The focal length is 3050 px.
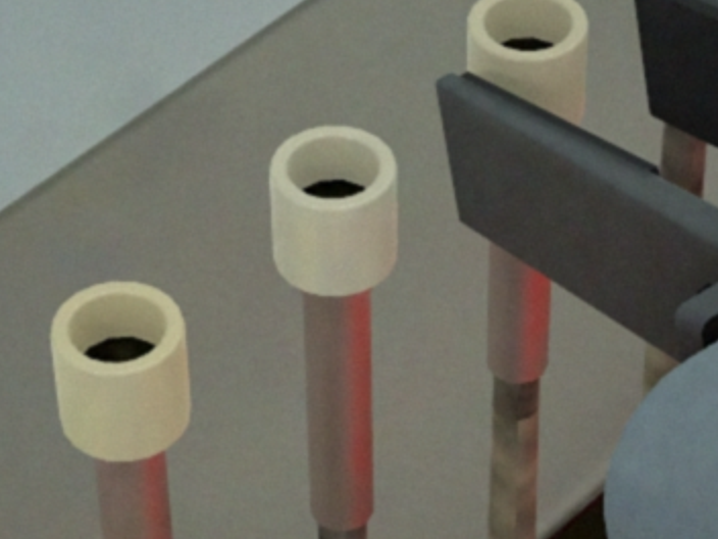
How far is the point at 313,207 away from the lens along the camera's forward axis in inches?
19.99

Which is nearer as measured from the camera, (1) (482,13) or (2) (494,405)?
(1) (482,13)

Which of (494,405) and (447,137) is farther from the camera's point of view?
(494,405)

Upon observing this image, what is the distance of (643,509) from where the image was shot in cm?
42.9

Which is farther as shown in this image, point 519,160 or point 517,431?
point 517,431

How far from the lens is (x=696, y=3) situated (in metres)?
0.539

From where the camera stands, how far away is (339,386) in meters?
0.543

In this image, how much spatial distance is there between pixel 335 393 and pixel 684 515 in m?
0.132

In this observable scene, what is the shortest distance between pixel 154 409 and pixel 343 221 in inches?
1.88

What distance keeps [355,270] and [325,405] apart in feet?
0.127

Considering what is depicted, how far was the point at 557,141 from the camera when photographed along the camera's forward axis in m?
0.506

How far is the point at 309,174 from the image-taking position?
0.525 meters

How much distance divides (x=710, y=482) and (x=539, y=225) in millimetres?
108

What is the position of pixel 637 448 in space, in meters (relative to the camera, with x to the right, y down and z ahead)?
(0.039, 0.025, 0.431)

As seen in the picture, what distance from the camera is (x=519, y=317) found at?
58.5 centimetres

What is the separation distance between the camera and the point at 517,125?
0.513 m

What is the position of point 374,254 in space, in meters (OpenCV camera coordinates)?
(0.003, -0.003, 0.518)
